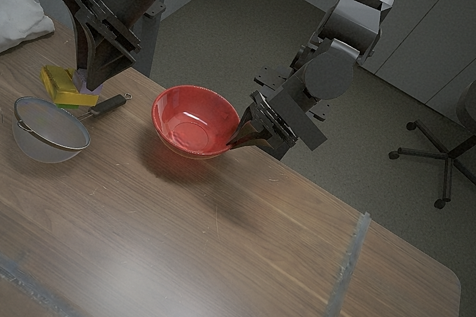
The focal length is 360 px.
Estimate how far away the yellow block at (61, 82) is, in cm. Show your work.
Actual size ≈ 7.4 cm
Edge pixels: (47, 65), (81, 105)
Apparent size = √((81 − 47)² + (105 − 65)²) = 52 px
Distance from the camera = focal length × actual size ÷ apparent size = 360 × 7.4 ÷ 52 = 51.2 cm
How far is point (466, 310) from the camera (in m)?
1.721
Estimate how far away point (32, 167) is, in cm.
60.1
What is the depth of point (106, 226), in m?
0.578
